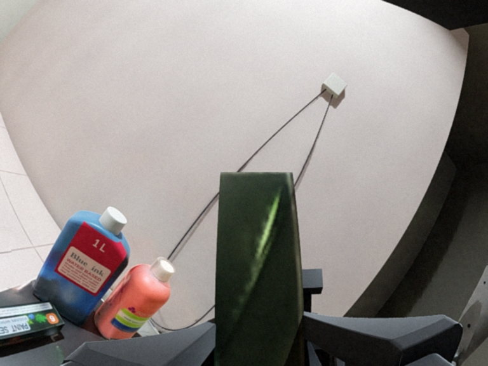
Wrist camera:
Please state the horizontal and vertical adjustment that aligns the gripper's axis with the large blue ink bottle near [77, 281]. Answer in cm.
It's 23.9 cm to the left and 5.7 cm down in the gripper's frame.
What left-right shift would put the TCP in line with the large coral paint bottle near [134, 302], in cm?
About 16.7 cm to the left, I think.
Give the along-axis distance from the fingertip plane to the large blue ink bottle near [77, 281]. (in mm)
Roughly 147 mm.
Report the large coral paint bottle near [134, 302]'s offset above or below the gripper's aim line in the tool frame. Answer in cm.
The TCP, moving up or down in gripper coordinates to center on the large coral paint bottle near [134, 302], needs to go 9.2 cm down.
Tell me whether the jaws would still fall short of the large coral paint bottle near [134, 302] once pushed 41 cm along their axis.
no
